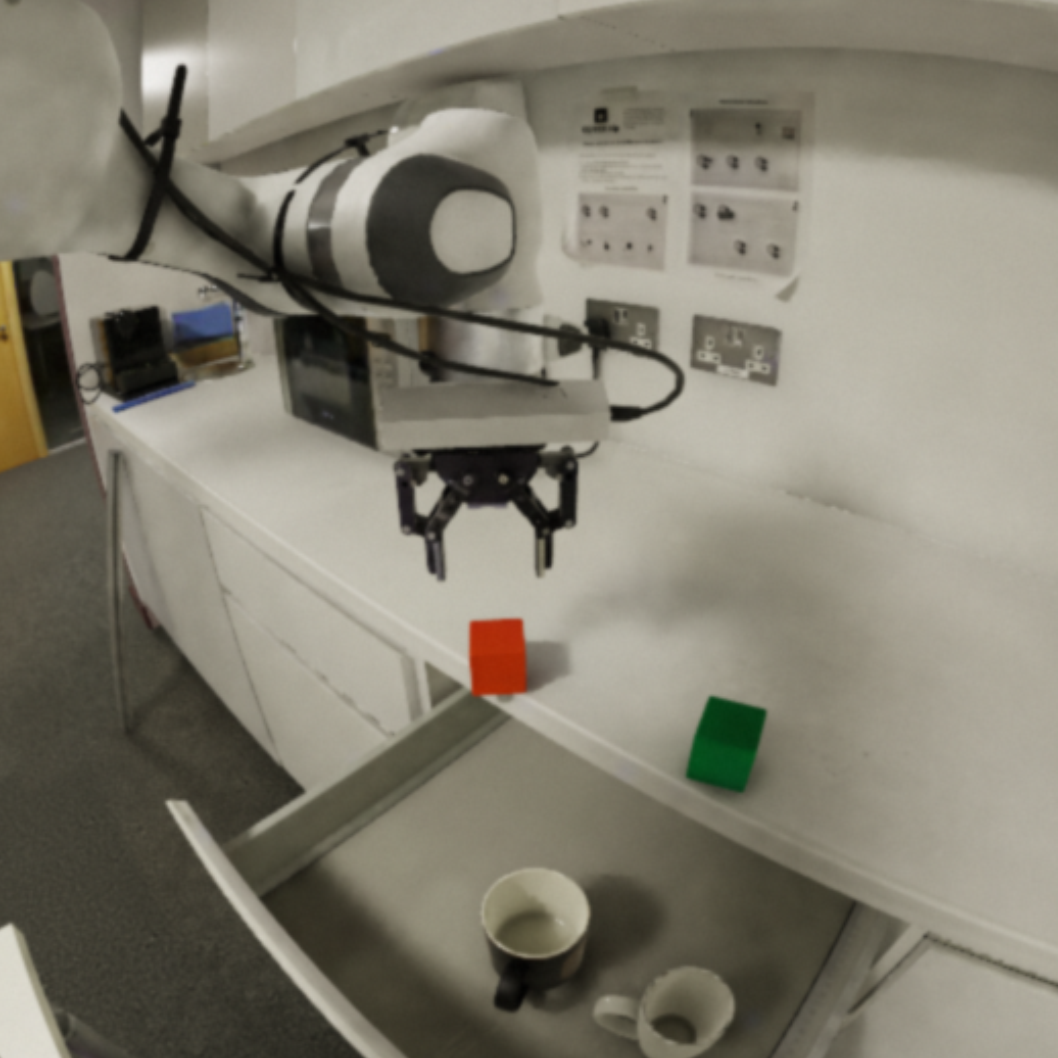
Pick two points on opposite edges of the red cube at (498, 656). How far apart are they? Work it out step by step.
Actual size ≈ 6.7 cm
Edge pixels: (498, 619), (498, 693)
Size in the image = 693 - 619 = 74 px
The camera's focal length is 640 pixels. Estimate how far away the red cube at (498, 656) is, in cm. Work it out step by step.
Distance = focal length × actual size / size in the image = 640 × 6.7 / 74 = 57.9 cm
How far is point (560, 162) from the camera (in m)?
0.963
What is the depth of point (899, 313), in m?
0.716
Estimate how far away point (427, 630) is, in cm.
64.0
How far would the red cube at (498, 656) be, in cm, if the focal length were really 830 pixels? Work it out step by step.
Distance = focal length × actual size / size in the image = 830 × 6.7 / 74 = 75.1 cm
